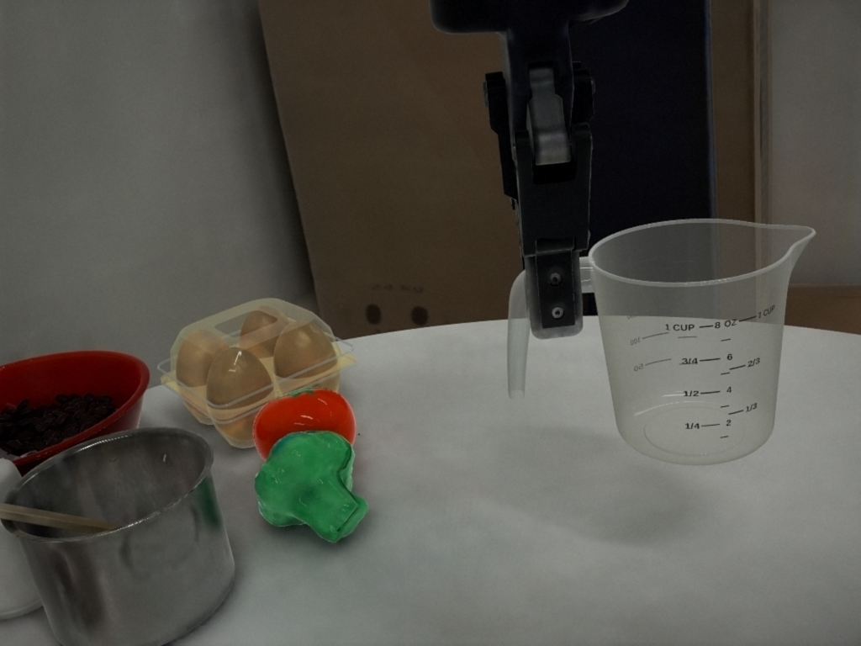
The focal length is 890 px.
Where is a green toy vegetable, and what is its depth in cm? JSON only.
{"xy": [308, 491], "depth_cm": 45.7}
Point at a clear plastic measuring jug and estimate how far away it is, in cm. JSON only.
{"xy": [663, 281], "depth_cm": 41.3}
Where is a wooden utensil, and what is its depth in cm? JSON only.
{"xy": [106, 526], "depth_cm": 41.7}
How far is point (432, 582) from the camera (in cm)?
41.8
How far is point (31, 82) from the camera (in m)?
0.858
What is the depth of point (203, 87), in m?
1.067
